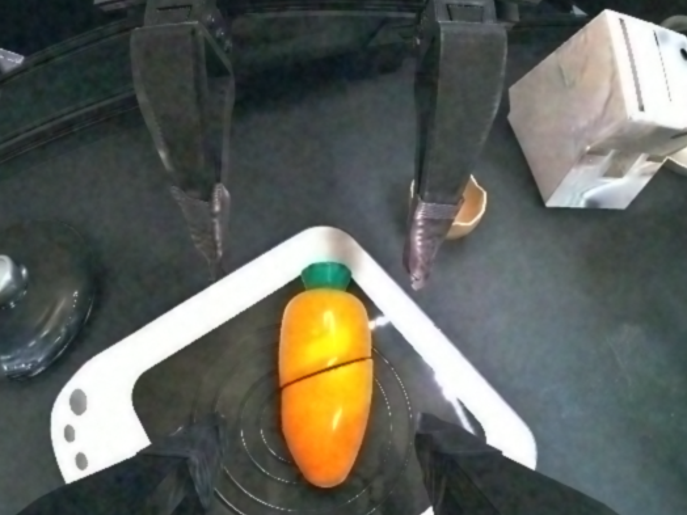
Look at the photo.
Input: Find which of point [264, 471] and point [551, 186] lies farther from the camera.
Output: point [551, 186]
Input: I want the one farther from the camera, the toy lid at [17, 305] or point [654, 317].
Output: point [654, 317]
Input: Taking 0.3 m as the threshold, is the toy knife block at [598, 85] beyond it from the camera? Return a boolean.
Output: False
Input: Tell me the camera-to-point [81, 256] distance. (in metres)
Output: 0.211
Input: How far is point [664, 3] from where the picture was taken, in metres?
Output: 0.318
